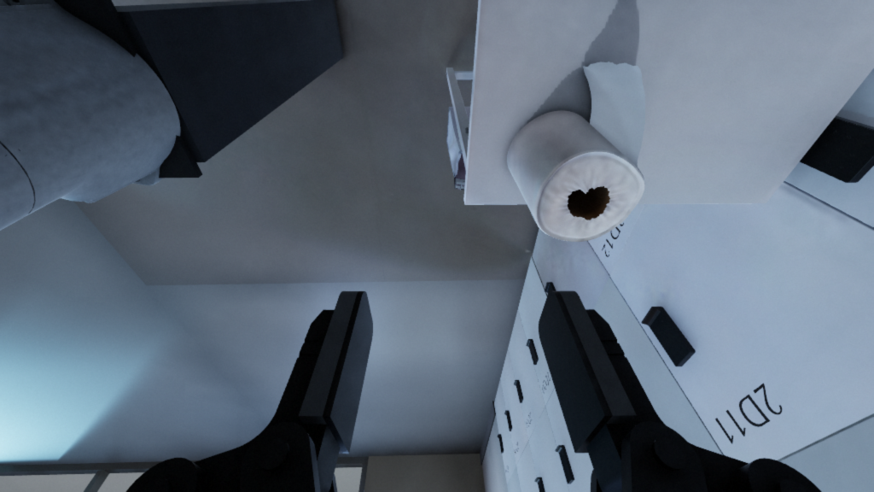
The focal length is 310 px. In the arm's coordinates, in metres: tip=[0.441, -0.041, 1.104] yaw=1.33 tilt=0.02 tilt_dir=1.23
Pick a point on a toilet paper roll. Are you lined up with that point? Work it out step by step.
Toilet paper roll: pixel (561, 193)
Going straight down, the gripper lands at: (432, 27)
Error right in the picture ≈ 0.107 m
Error up in the picture ≈ -0.057 m
Picture right, in the arm's axes = (cos(yaw), sin(yaw)) = (cos(1.33), sin(1.33)) = (0.238, 0.971)
Picture up, in the arm's axes = (-sin(yaw), cos(yaw)) = (-0.971, 0.238)
Move = error right × picture right + error up × picture up = 0.107 × (0.238, 0.971) + (-0.057) × (-0.971, 0.238) = (0.081, 0.090) m
New position = tip + move = (0.441, -0.041) + (0.081, 0.090) = (0.522, 0.049) m
Distance to move = √(0.081² + 0.090²) = 0.121 m
Lined up (within 0.02 m)? 0.121 ≥ 0.02, so no
